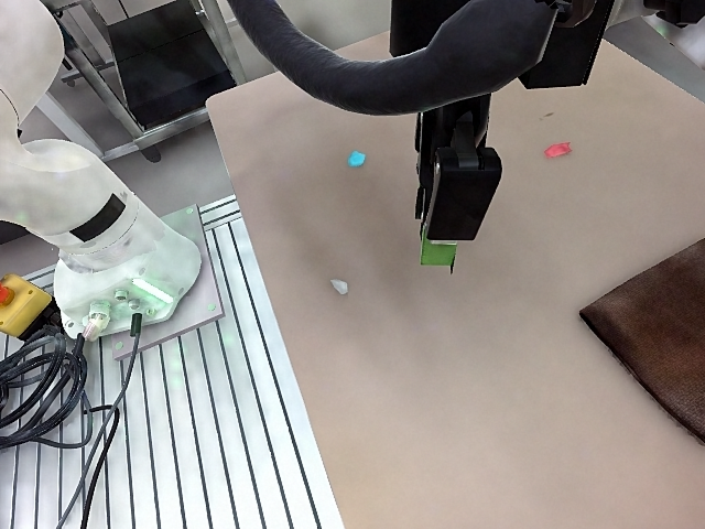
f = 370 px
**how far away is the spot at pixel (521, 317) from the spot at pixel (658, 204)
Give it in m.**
About 0.213 m

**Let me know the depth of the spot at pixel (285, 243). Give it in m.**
About 0.451 m

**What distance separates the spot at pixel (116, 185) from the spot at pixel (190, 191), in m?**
About 1.449 m

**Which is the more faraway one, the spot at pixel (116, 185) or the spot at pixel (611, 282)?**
The spot at pixel (116, 185)

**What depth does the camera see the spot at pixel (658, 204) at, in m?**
About 0.412 m

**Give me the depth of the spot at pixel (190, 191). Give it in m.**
About 1.791 m

